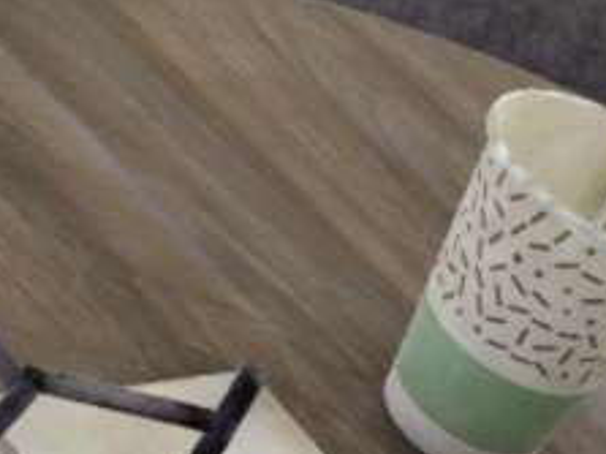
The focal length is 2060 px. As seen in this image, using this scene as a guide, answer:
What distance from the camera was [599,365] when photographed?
68.8cm

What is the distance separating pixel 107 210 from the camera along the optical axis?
753mm

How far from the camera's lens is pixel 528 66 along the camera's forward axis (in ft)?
6.319

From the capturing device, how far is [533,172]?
72.7 centimetres

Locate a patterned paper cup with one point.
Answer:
(509, 360)

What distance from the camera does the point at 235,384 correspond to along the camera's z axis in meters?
0.516

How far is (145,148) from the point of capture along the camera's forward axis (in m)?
0.798

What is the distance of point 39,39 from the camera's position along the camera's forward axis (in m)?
0.829

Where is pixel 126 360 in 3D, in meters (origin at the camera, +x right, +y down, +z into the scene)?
(-0.059, 0.045, 0.687)

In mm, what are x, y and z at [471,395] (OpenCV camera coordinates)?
(56, 56, 697)

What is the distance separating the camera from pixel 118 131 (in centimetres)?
79.9
